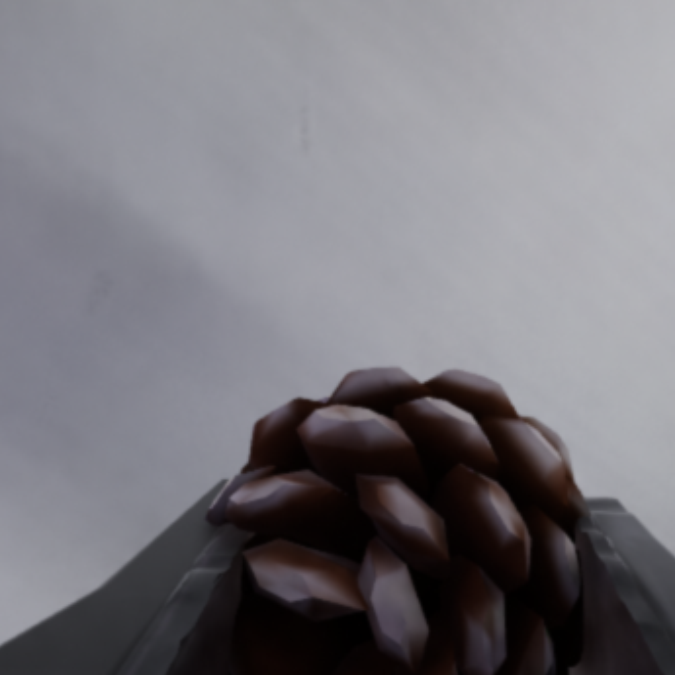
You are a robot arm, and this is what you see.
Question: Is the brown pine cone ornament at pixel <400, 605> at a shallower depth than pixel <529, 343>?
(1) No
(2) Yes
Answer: 2

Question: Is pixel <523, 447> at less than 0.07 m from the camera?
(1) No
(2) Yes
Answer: 1

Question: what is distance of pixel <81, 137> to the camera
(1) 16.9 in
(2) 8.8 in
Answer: 2

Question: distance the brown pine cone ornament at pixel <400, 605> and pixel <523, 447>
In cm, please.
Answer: 2.1 cm.

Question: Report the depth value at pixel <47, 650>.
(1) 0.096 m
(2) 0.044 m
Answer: 1

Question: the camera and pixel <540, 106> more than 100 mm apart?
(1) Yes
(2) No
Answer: 1

